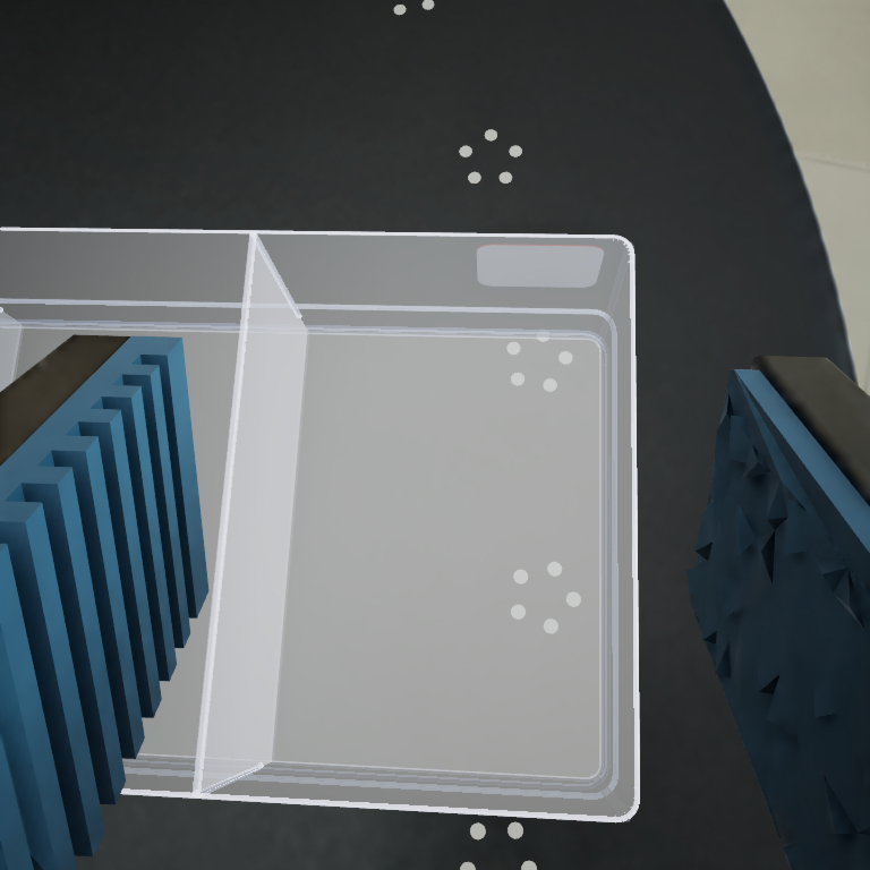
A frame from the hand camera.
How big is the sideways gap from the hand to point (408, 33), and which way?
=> 0.5 in to the left, roughly.
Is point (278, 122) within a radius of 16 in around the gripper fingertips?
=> Yes
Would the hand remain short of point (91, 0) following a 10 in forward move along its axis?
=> No
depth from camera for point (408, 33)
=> Roughly 9.2 in from the viewpoint.
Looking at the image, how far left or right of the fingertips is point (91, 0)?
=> Approximately 3.9 in to the left.
